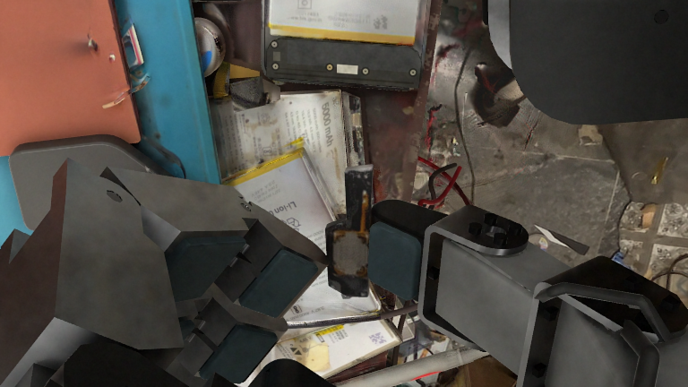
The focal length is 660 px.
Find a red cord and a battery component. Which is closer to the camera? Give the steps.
Red cord: pixel (443, 193), depth ~ 46.7 cm
Battery component: pixel (266, 91), depth ~ 30.2 cm
Compare the depths: 30.2 < 46.7
Closer: battery component
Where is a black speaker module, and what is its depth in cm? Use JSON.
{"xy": [355, 282], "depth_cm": 22.2}
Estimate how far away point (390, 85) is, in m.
0.29
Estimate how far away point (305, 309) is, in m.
0.34
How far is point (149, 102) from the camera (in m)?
0.29
